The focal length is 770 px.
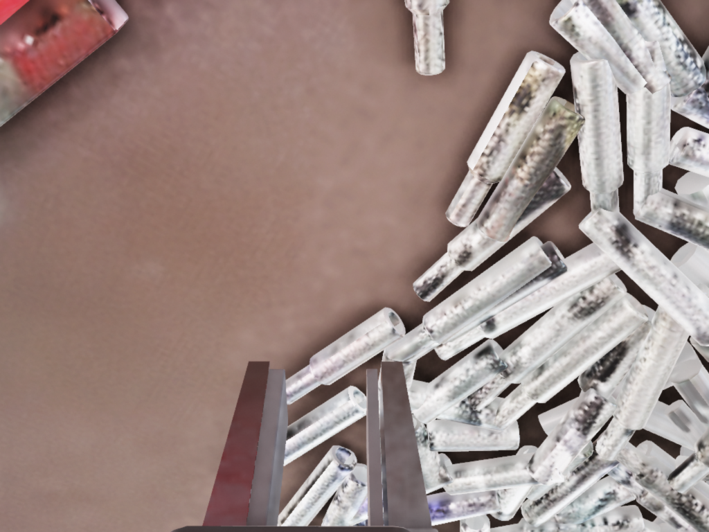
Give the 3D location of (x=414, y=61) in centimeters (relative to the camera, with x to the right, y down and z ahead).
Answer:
(1.3, -4.4, 16.7)

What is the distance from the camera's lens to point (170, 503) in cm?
24.2

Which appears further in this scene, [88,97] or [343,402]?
[343,402]

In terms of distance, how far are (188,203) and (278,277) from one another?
2.9 cm

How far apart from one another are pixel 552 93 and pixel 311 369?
9.2cm

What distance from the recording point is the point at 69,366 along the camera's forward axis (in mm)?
212

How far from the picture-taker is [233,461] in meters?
0.13

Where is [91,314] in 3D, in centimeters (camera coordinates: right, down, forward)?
(-6.9, 1.3, 20.2)

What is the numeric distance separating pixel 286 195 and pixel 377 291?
35mm

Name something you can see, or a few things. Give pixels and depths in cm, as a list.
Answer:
- loose sleeve (431, 45): 15.7 cm

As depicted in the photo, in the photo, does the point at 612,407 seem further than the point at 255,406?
Yes

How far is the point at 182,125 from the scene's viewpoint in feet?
0.57

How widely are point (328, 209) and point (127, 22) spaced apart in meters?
0.06

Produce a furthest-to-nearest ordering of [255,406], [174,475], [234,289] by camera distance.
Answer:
1. [174,475]
2. [234,289]
3. [255,406]

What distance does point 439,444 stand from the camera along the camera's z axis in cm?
21.5

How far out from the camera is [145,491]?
23.8 cm

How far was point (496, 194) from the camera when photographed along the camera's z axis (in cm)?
17.6

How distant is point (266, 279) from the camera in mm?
197
